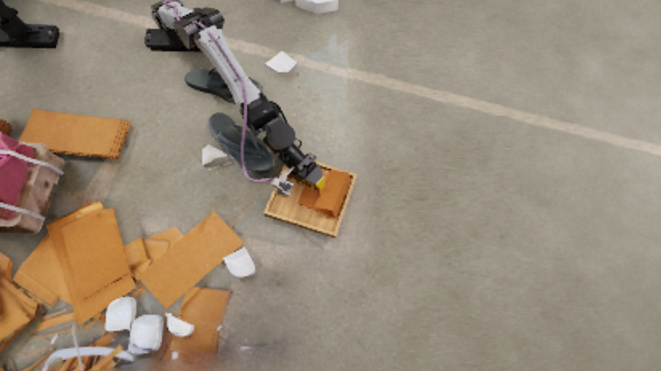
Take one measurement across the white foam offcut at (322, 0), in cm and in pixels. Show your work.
Real size ≈ 15.0 cm
Endpoints: (295, 0), (338, 0)
Size in pixels = 338 - 295 = 43 px
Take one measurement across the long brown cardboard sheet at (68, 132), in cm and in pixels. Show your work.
Real size ≈ 23.9 cm
Endpoints: (25, 127), (115, 138)
Size in pixels = sqrt((115 - 25)^2 + (138 - 127)^2) = 91 px
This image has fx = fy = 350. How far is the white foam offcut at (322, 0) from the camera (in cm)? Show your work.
Distance from the camera = focal length * real size / size in pixels = 350 * 15.0 / 43 = 122.1 cm
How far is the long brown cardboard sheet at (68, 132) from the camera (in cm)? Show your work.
Distance from the camera = focal length * real size / size in pixels = 350 * 23.9 / 91 = 91.9 cm
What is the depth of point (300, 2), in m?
1.22
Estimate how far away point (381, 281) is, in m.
0.95
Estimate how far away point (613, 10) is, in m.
1.43
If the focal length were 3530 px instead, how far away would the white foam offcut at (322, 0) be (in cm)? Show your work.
Distance from the camera = focal length * real size / size in pixels = 3530 * 15.0 / 43 = 1231.4 cm
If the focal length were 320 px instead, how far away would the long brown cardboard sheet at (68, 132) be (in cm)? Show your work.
Distance from the camera = focal length * real size / size in pixels = 320 * 23.9 / 91 = 84.0 cm
